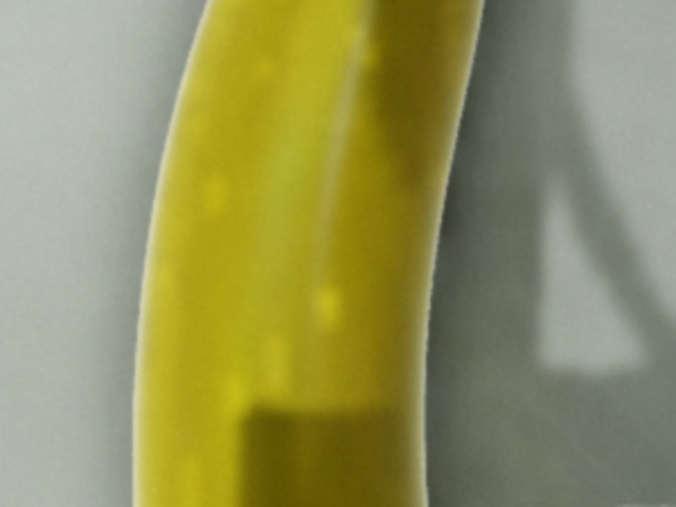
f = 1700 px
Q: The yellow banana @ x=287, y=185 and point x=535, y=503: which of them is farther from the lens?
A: Point x=535, y=503 is the more distant one.
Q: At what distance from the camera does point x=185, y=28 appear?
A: Maybe 8.7 inches.
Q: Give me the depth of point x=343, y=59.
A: I'd estimate 7.6 inches.
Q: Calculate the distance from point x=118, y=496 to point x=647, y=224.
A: 3.2 inches or so.
